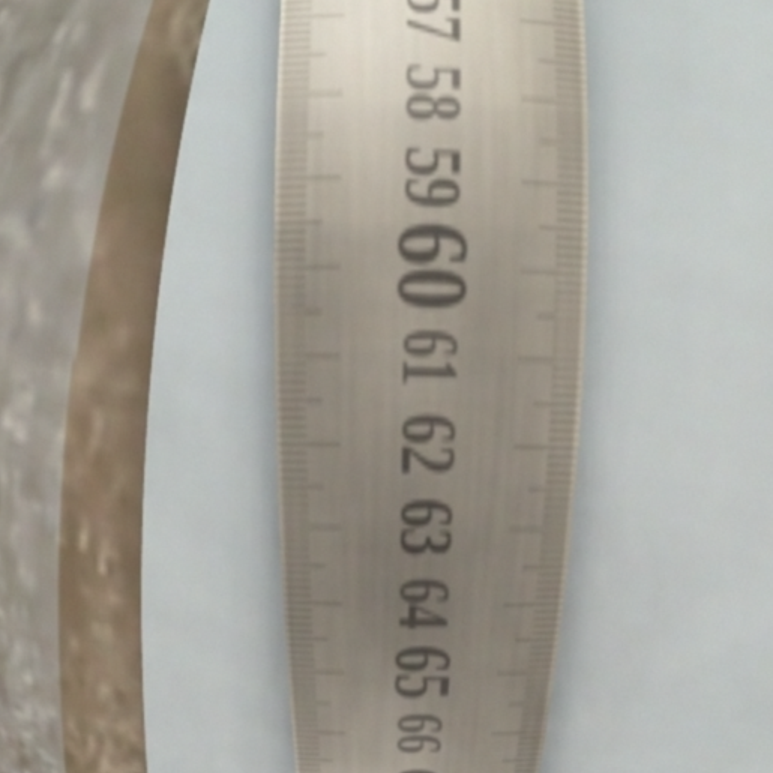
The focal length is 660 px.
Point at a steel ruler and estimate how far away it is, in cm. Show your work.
Location: (478, 446)
Edges: (277, 472), (576, 472)
Size in pixels = 576 − 277 = 299 px
True size ≈ 3.5 cm
Depth = focal length × true size / size in pixels = 660 × 3.5 / 299 = 7.7 cm
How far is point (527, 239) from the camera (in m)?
0.069
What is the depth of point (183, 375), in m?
0.075
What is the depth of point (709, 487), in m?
0.079
